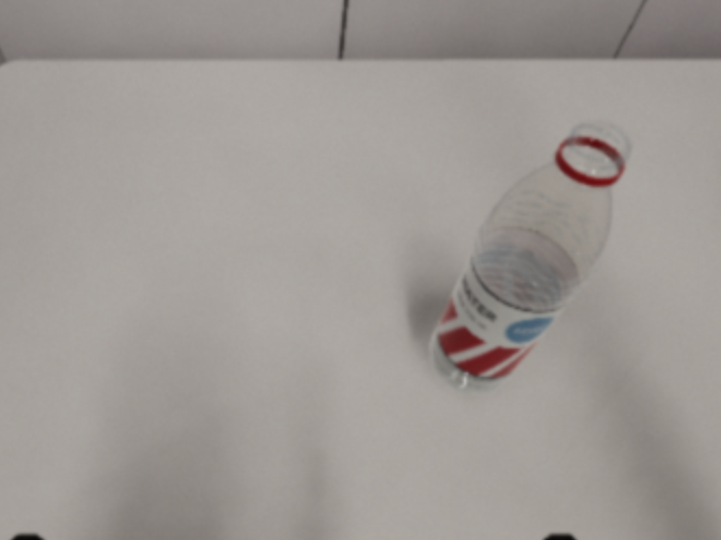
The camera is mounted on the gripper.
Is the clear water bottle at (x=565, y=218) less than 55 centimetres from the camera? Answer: yes
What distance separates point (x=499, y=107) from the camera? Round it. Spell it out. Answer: sixty-four centimetres
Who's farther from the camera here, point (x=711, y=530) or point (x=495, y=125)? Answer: point (x=495, y=125)
